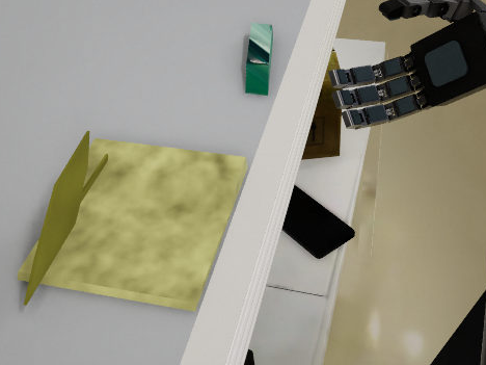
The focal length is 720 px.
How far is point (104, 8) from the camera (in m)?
0.754
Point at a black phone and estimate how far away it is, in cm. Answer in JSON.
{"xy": [312, 235], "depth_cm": 112.4}
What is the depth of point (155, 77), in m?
0.643
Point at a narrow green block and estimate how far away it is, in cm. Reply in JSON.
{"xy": [258, 41], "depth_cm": 65.7}
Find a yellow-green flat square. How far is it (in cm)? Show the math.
Location: (161, 209)
Endpoints: (45, 216), (218, 244)
Size in the image = √((218 − 45)² + (244 − 216)²) = 175 px
Physical size ≈ 11.2 cm
Distance from the camera = focal length × physical size / size in the image = 720 × 11.2 / 175 = 46.1 cm
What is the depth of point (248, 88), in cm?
61.3
